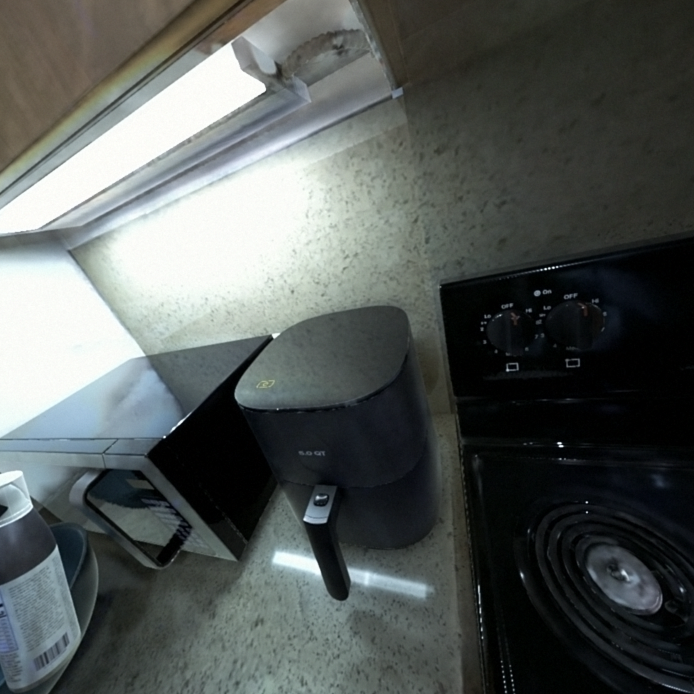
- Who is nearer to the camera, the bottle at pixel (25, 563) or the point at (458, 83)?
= bottle at pixel (25, 563)
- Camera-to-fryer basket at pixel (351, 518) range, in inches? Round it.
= 15
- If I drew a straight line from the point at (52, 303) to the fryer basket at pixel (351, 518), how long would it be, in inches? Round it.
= 33
